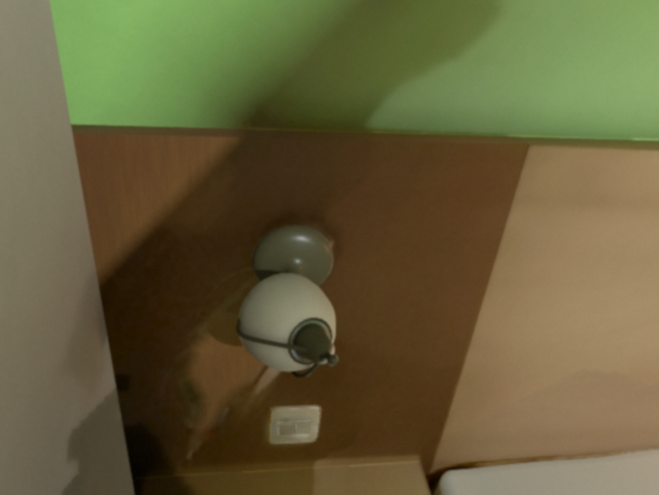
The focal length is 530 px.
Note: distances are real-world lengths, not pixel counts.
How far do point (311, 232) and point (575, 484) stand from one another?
0.702 meters

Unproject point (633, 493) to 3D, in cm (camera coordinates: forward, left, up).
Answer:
(95.6, -54.5, -44.0)

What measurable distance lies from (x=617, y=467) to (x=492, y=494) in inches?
10.44

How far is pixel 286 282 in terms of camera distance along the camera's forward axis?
60.3cm

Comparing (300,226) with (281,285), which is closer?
(281,285)

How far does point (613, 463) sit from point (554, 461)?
0.112m

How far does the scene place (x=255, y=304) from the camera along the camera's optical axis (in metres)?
0.591

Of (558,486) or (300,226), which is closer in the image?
(300,226)

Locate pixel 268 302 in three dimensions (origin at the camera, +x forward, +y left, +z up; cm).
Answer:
(58.2, 6.7, -6.0)

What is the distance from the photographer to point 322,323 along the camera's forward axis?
1.886 feet

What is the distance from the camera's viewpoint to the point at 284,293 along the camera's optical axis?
585 mm

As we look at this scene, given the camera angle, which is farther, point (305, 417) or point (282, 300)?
point (305, 417)

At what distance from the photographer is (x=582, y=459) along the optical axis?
1.017m

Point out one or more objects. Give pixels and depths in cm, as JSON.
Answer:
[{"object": "white wall lamp shade", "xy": [295, 336], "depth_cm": 56.1}, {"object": "wall switch plate", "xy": [308, 410], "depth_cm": 86.4}]

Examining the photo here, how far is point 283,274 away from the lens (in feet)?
2.040

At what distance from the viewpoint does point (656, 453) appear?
1035 millimetres

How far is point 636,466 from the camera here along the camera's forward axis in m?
1.005
